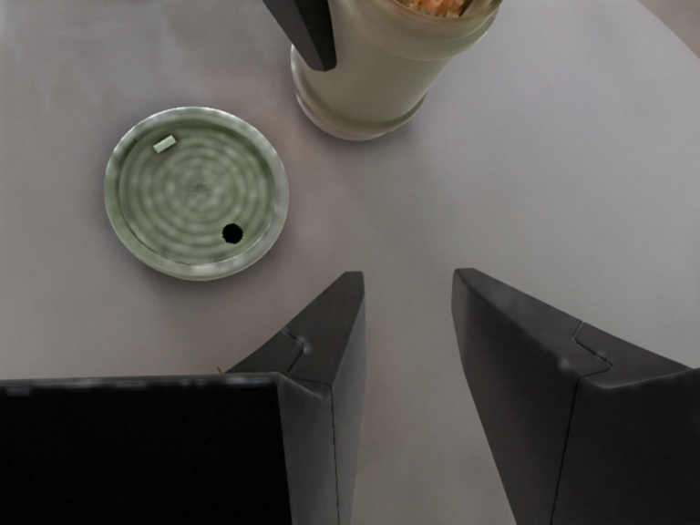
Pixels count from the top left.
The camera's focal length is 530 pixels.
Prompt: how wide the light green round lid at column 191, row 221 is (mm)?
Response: 50 millimeters

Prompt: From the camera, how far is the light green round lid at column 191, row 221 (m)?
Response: 0.148 meters

